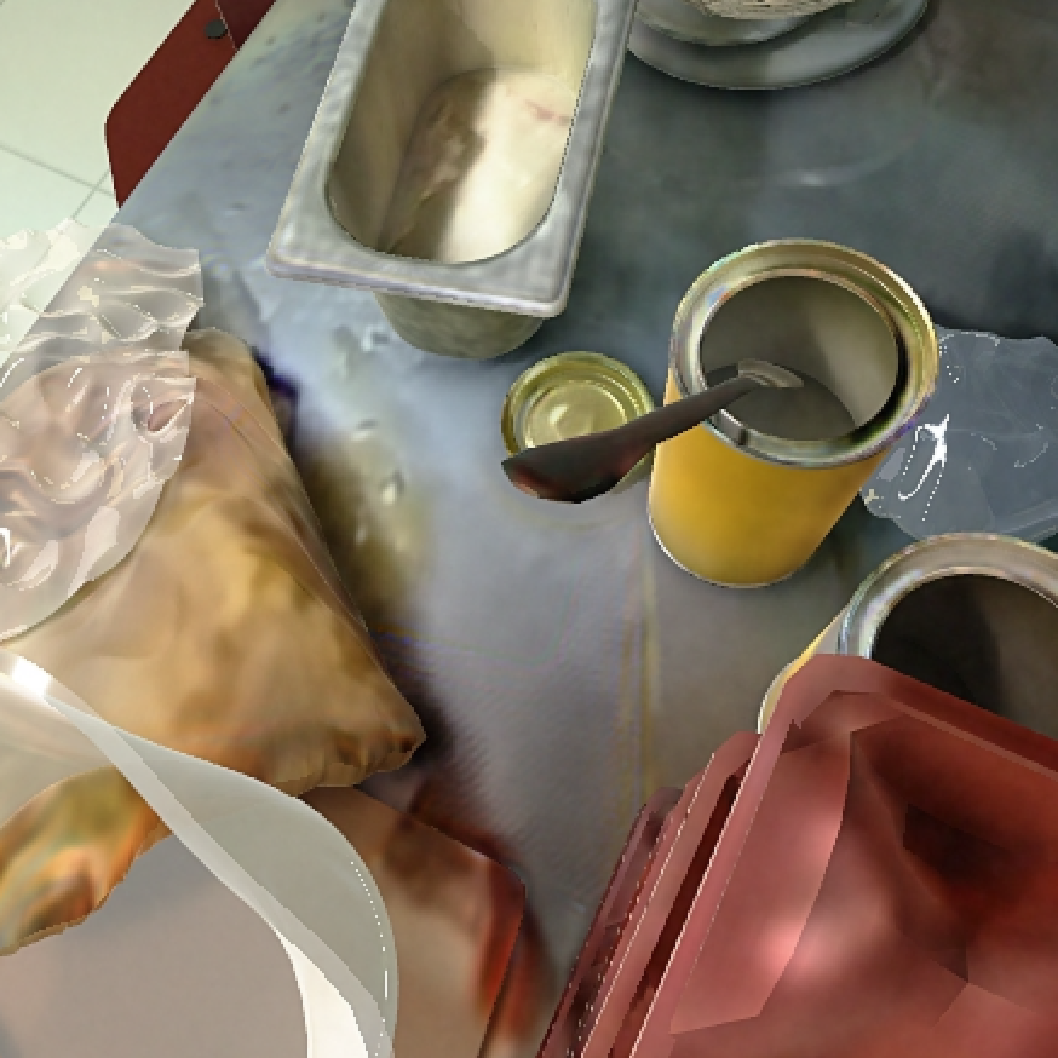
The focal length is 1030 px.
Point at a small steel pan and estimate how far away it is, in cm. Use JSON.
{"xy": [483, 73], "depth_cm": 47.1}
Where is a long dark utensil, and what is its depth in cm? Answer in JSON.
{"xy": [572, 466], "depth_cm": 17.5}
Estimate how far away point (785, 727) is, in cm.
10.8
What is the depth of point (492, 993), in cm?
35.9
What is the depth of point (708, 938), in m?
0.099
